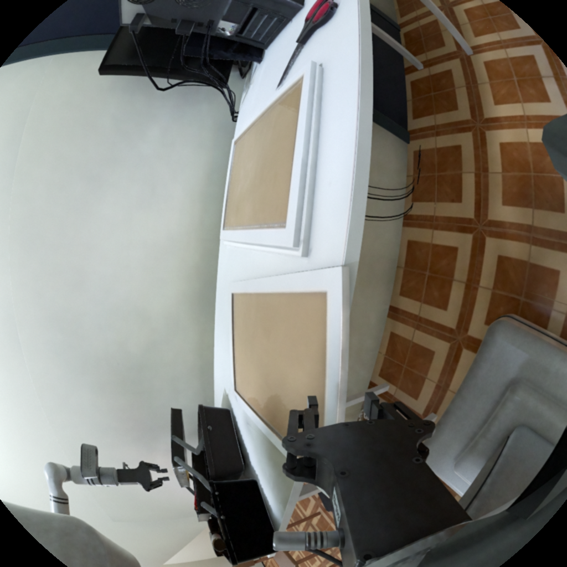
Give me the depth of the black toolbox at pixel 245,529. Measure in millimetres. Just the number.
=> 282
How far off is the point at 537,320 from whoever took this picture (millimetres)? Just the number.
=> 466
Assess if the point at 240,176 is at a larger distance from the camera than the point at 406,493.
=> yes
Need the farther of the point at 128,395 and the point at 137,185 from the camera.
=> point at 128,395
Distance of the point at 142,360 from the lens (millimetres)? Just the number.
=> 602
